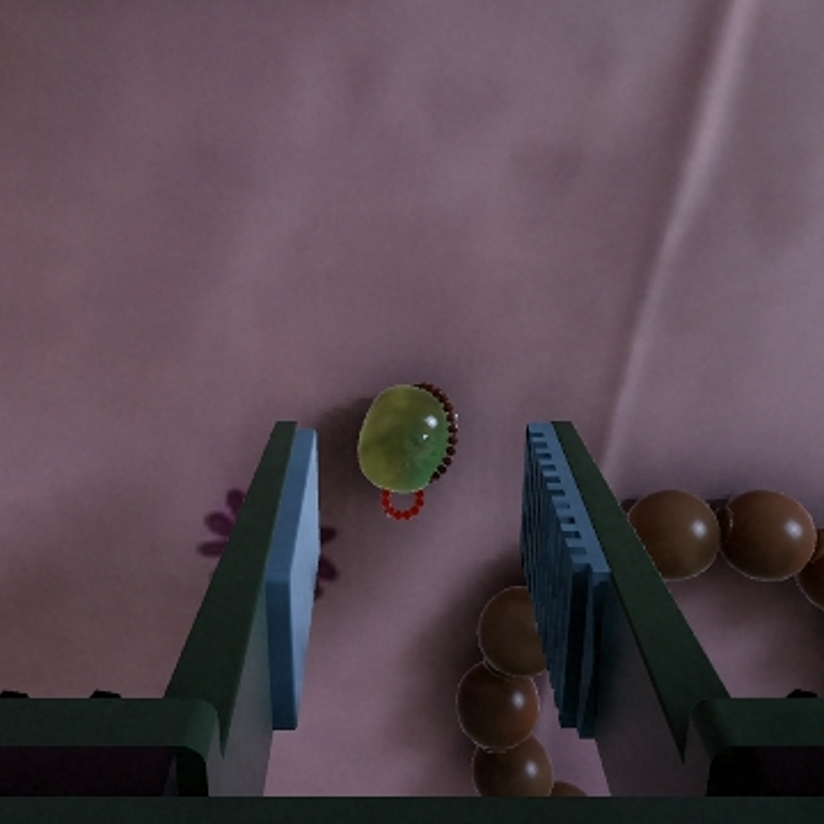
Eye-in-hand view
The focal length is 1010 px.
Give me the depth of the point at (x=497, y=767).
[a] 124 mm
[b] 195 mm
[b]
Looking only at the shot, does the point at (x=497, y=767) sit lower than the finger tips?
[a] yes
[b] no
[a]
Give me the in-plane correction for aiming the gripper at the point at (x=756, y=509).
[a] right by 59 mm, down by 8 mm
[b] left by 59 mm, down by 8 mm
[a]
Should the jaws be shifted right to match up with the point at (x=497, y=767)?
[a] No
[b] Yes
[b]
